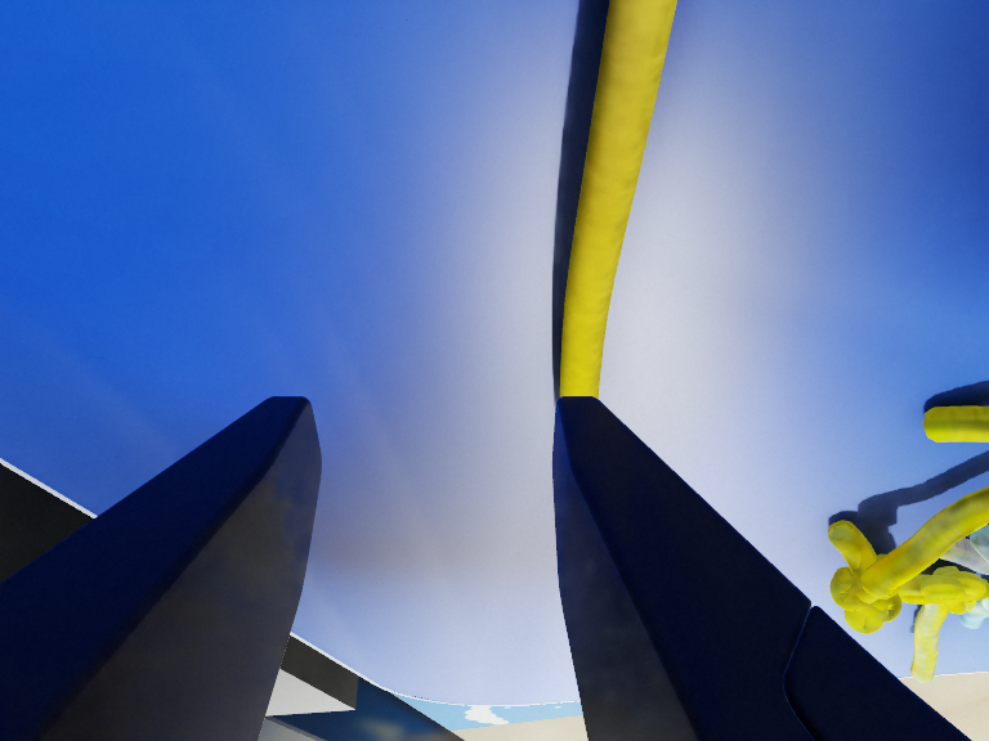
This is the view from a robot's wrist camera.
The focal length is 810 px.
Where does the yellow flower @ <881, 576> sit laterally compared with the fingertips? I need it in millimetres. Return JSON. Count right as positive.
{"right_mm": 112}
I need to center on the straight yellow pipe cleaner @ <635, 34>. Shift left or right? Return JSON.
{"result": "right"}
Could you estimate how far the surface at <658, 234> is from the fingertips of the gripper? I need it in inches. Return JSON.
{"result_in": 2.8}
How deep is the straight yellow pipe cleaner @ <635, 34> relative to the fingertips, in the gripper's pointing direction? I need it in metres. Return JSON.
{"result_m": 0.037}
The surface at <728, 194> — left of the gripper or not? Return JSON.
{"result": false}
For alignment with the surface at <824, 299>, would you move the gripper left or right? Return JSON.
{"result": "right"}
